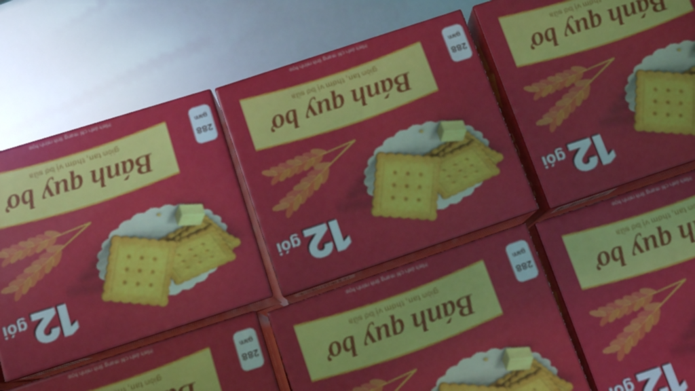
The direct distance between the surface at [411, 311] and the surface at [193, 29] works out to 0.234 m.
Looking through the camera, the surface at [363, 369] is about 0.331 m away.
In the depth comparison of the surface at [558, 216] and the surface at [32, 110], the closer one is the surface at [558, 216].
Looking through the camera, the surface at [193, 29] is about 0.486 m away.
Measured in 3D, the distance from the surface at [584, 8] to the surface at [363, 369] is 0.174 m.
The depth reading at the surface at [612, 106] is 0.349 m.
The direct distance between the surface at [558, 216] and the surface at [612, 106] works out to 0.051 m.
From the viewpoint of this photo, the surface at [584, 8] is 0.356 m away.
